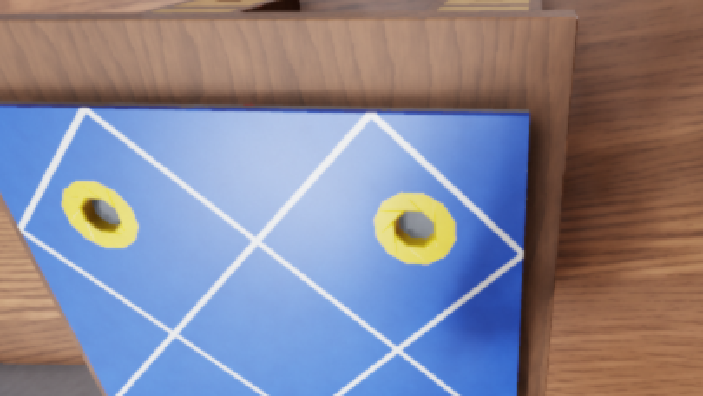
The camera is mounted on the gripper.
1. Which lies at a shorter distance from the camera: the spot at pixel <262, 372> or the spot at pixel <639, 125>? Reply in plain English.
In the depth comparison of the spot at pixel <262, 372> and the spot at pixel <639, 125>, the closer one is the spot at pixel <262, 372>.
2. What is the distance between the spot at pixel <118, 233> and the spot at pixel <672, 158>, measured point to point? Reply in plain English.
The actual distance between the spot at pixel <118, 233> and the spot at pixel <672, 158> is close to 0.204m.
3. Relative to the camera, is the spot at pixel <223, 395> nearer than the spot at pixel <153, 190>?
no
4. hey which is further back, the spot at pixel <118, 233> or the spot at pixel <672, 158>
Reply in plain English.
In terms of distance to the camera, between the spot at pixel <118, 233> and the spot at pixel <672, 158> the larger belongs to the spot at pixel <672, 158>.
5. how far between the spot at pixel <353, 270> and the panel @ <278, 310>
Reply in plain English.
The panel @ <278, 310> lies at a distance from the spot at pixel <353, 270> of about 0.025m.
6. How much distance separates the camera from the spot at pixel <353, 270>? Reply in plain English.
The spot at pixel <353, 270> has a depth from the camera of 0.127m.
7. What's the z-distance of the panel @ <278, 310> from the camera? Reply in plain English.
Looking through the camera, the panel @ <278, 310> is about 0.139m away.
